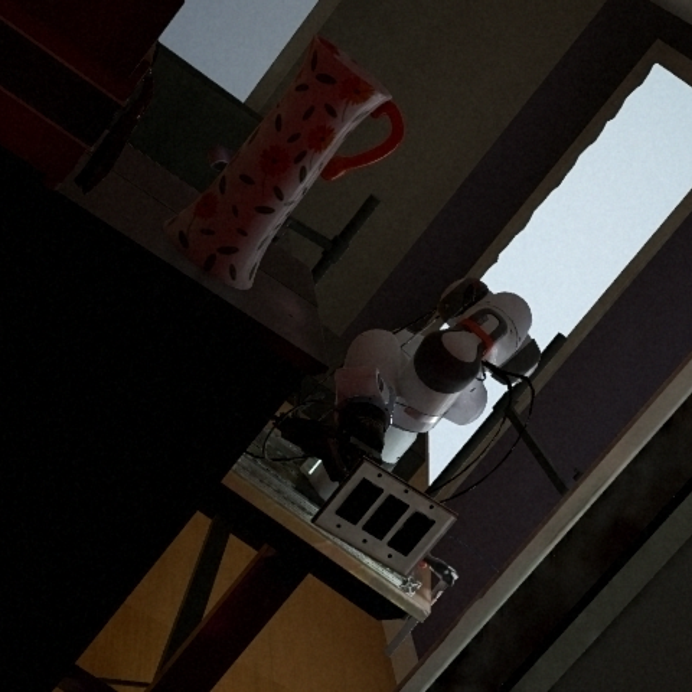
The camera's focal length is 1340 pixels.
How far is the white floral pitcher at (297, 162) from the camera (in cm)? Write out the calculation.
Actual size ≈ 35.1 cm
Opposite edges: (209, 275), (369, 73)
Apparent size = √((369 − 209)² + (275 − 73)²) = 258 px
Distance = focal length × actual size ÷ apparent size = 1340 × 35.1 ÷ 258 = 182.3 cm
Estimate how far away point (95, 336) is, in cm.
173.8
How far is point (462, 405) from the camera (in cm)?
271.5
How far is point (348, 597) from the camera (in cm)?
281.2
